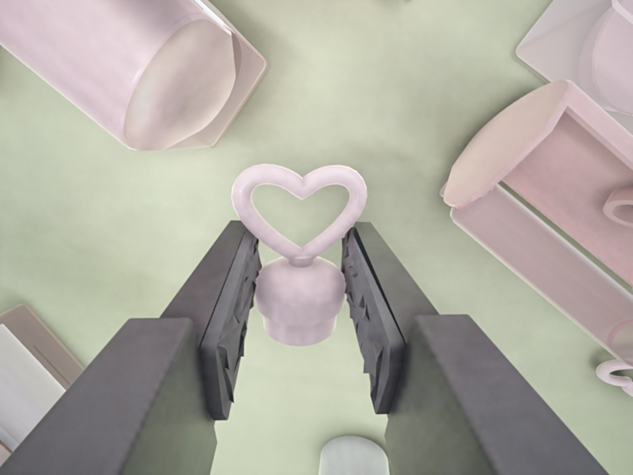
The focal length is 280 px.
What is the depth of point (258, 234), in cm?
6.2
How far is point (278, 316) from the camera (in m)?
0.06
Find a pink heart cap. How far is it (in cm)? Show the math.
Pixel: (294, 301)
Edge pixels: (296, 346), (299, 175)
Apparent span = sqrt((299 - 296)^2 + (346 - 175)^2) = 171 px
Physical span ≈ 3.8 cm
Depth = focal length * physical span / apparent span = 280 * 3.8 / 171 = 6.2 cm
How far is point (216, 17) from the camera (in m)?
0.08
